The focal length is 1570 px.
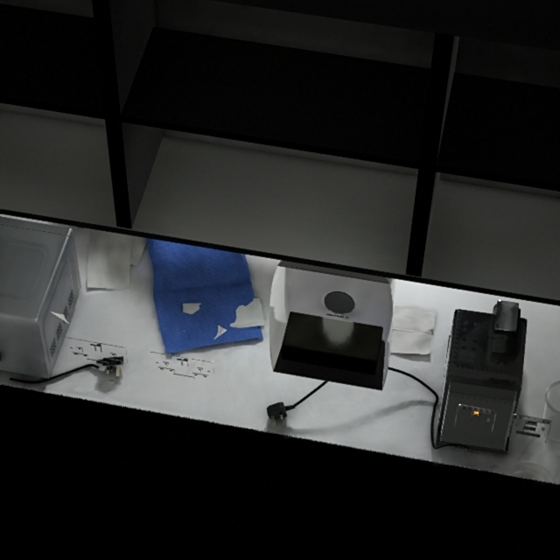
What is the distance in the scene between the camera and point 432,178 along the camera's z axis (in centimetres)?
292.2

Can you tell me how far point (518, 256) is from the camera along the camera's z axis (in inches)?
125.80

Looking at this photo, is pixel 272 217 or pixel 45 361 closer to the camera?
pixel 272 217

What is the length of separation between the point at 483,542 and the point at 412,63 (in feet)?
4.572

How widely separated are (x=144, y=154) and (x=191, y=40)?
277 mm

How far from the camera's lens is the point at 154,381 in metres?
3.819

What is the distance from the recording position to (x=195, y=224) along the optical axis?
127.54 inches

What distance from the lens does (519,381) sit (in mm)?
3538

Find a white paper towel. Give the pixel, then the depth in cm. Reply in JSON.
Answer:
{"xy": [135, 245], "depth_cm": 407.5}

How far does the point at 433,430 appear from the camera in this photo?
3.742 meters

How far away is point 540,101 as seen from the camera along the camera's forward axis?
2996 millimetres

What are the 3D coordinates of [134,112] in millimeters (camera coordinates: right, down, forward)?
(-275, -316, 2965)

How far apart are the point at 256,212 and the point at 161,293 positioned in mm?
775

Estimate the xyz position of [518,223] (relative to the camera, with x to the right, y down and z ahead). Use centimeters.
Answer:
(49.3, -11.7, 324.9)

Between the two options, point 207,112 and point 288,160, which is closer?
point 207,112

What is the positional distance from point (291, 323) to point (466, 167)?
0.743 metres

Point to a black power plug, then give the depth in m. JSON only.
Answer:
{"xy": [274, 413], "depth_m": 3.726}

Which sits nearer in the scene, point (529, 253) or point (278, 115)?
point (278, 115)

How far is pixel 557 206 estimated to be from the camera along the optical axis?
3279 millimetres
